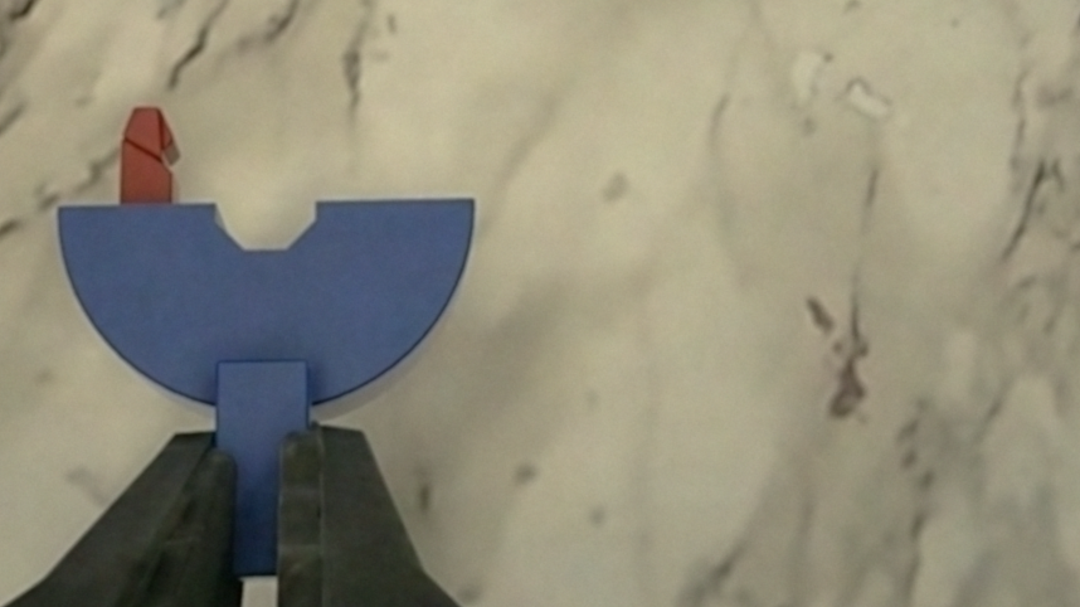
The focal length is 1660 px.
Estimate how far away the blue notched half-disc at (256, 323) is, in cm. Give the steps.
True size ≈ 3.2 cm
Opposite edges: (79, 205), (371, 400)
Size in the image = √((371 − 79)² + (400 − 205)²) = 351 px
Distance = focal length × true size / size in the image = 1660 × 3.2 / 351 = 15.1 cm
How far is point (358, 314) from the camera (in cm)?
14.7
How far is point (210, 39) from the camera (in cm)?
21.1
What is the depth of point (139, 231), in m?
0.150
